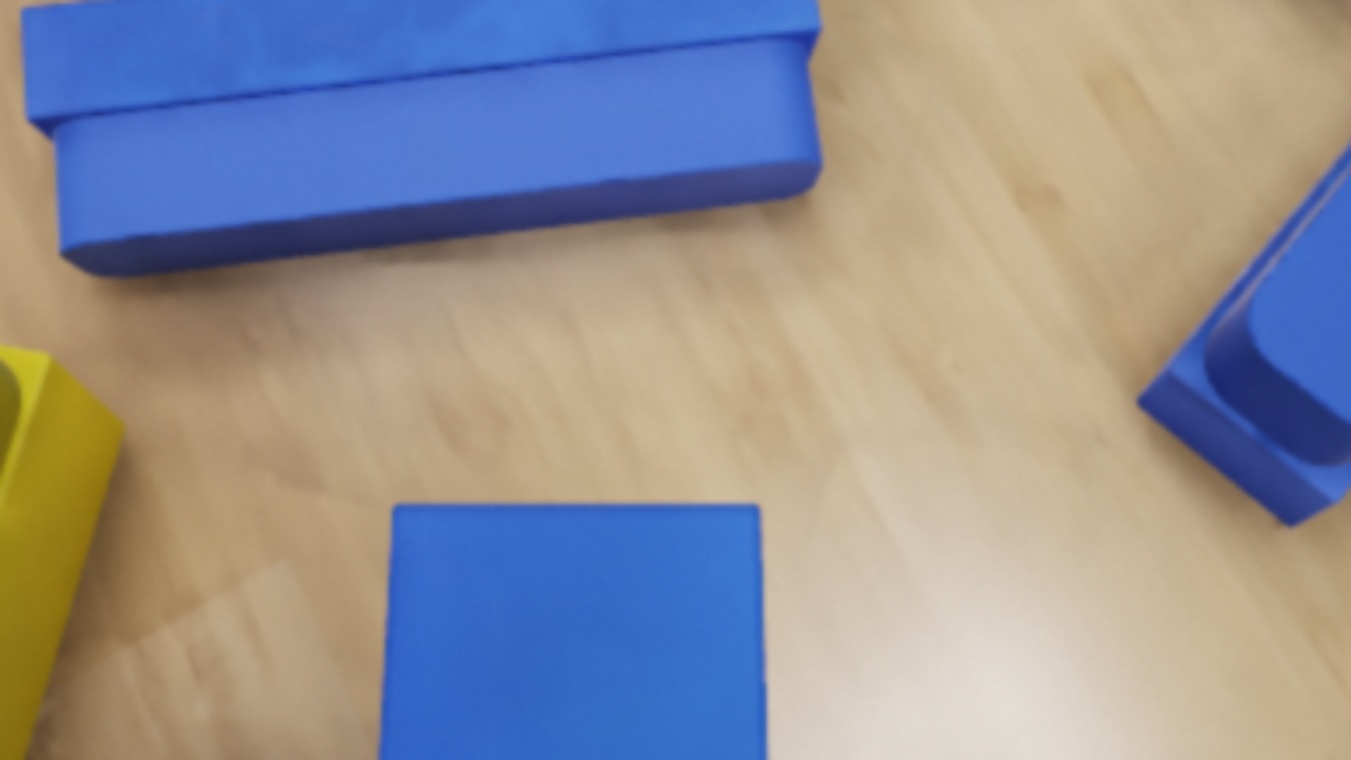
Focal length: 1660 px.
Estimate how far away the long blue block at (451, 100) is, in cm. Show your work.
Actual span: about 12.0 cm
Edge pixels: (53, 145), (807, 61)
Apparent span = sqrt((807 - 53)^2 + (145 - 61)^2) = 759 px
Distance from the camera = focal length * actual span / apparent span = 1660 * 12.0 / 759 = 26.2 cm
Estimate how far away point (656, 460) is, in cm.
27.1
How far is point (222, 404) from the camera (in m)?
0.275
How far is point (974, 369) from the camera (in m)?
0.277
